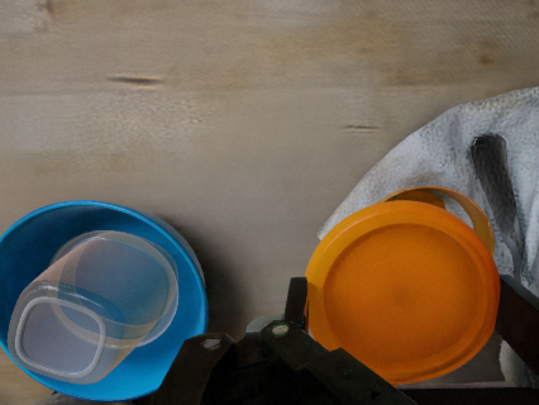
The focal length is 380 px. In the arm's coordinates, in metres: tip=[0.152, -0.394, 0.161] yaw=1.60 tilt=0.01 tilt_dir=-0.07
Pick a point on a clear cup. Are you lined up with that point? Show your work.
Clear cup: pixel (92, 294)
Going straight down, the gripper lands at: (371, 236)
Error right in the picture ~ -0.135 m
Error up in the picture ~ -0.007 m
Picture right, in the arm's axes = (cos(yaw), sin(yaw)) = (cos(1.60), sin(1.60)) = (-0.029, 1.000)
Picture up, in the arm's axes = (-sin(yaw), cos(yaw)) = (-1.000, -0.029)
Move = error right * picture right + error up * picture up = -0.135 * (-0.029, 1.000) + (-0.007) * (-1.000, -0.029) = (0.011, -0.135) m
New position = tip + move = (0.152, -0.394) + (0.011, -0.135) = (0.163, -0.529) m
Distance to move = sqrt(0.011**2 + (-0.135)**2) = 0.135 m
Lined up (within 0.02 m)? 0.135 >= 0.02, so no
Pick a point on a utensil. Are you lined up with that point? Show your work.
Utensil: pixel (486, 171)
Going straight down, the gripper lands at: (371, 236)
Error right in the picture ~ 0.068 m
Error up in the picture ~ 0.041 m
Picture right, in the arm's axes = (cos(yaw), sin(yaw)) = (cos(1.60), sin(1.60)) = (-0.029, 1.000)
Picture up, in the arm's axes = (-sin(yaw), cos(yaw)) = (-1.000, -0.029)
Move = error right * picture right + error up * picture up = 0.068 * (-0.029, 1.000) + 0.041 * (-1.000, -0.029) = (-0.043, 0.067) m
New position = tip + move = (0.152, -0.394) + (-0.043, 0.067) = (0.109, -0.327) m
Distance to move = sqrt((-0.043)**2 + 0.067**2) = 0.080 m
Lined up (within 0.02 m)? 0.080 >= 0.02, so no
